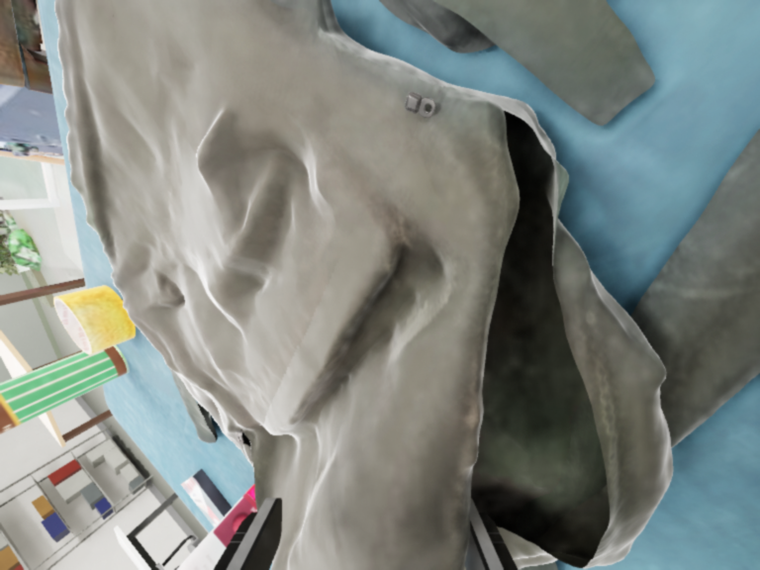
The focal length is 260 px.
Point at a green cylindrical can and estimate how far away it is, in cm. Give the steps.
Location: (52, 389)
Opposite edges: (47, 365), (65, 402)
Size in the image = sqrt((65 - 47)^2 + (402 - 365)^2) = 41 px
Real size ≈ 6.3 cm
Distance from the camera = focal length * real size / size in the image = 260 * 6.3 / 41 = 40.0 cm
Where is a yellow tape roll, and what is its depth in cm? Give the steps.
Location: (99, 331)
Opposite edges: (84, 290), (107, 348)
Size in the image = sqrt((107 - 84)^2 + (348 - 290)^2) = 62 px
Real size ≈ 8.5 cm
Distance from the camera = focal length * real size / size in the image = 260 * 8.5 / 62 = 35.6 cm
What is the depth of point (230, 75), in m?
0.118
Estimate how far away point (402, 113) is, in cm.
9.0
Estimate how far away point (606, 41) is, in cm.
8.4
